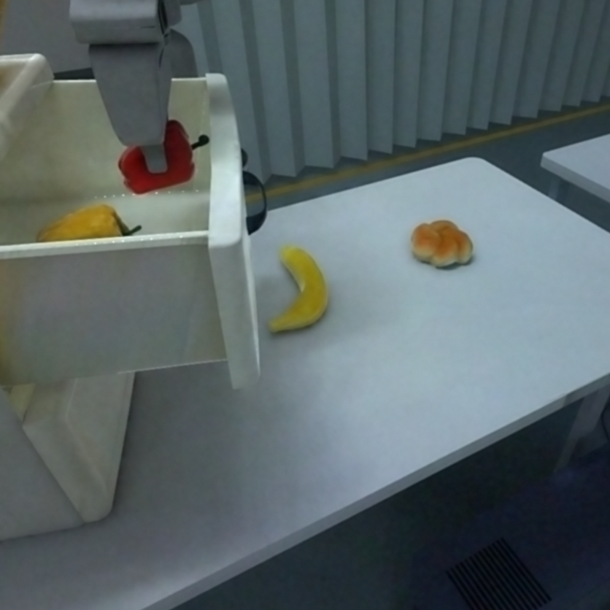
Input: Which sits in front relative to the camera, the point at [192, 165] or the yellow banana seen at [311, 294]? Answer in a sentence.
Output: Of the point at [192, 165] and the yellow banana seen at [311, 294], the lower depth value goes to the point at [192, 165].
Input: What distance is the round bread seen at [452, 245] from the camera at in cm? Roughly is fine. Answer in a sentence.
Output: The round bread seen at [452, 245] appears at a camera distance of 82 centimetres.
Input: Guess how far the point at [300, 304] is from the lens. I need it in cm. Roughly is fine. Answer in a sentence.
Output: Relative to the camera, the point at [300, 304] sits at a depth of 74 centimetres.
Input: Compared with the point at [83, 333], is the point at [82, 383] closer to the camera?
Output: No.
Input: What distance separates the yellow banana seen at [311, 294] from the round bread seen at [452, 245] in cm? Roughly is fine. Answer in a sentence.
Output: Taking depth into account, the yellow banana seen at [311, 294] and the round bread seen at [452, 245] are 25 centimetres apart.
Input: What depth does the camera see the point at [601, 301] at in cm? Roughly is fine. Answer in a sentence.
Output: The distance between the camera and the point at [601, 301] comes out to 74 centimetres.
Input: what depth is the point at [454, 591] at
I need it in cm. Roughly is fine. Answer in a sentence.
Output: The point at [454, 591] is at a depth of 76 centimetres.
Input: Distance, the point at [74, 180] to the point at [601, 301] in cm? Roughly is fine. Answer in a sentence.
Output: The actual distance between the point at [74, 180] and the point at [601, 301] is close to 74 centimetres.
